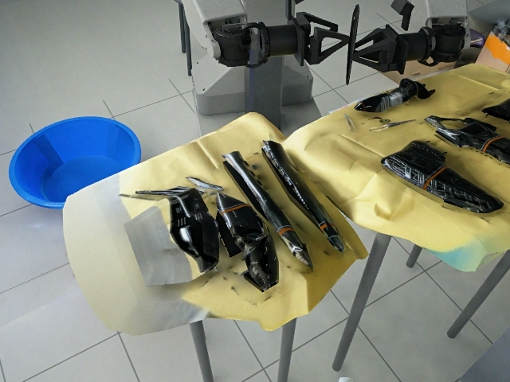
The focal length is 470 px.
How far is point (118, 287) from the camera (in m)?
0.887
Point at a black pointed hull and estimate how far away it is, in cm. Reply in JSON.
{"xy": [264, 273], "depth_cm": 82.2}
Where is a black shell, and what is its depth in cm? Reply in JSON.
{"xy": [186, 224], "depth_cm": 91.4}
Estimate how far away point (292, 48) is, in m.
0.895
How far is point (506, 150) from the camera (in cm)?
90.6
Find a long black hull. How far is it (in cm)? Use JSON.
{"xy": [264, 198], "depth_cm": 93.9}
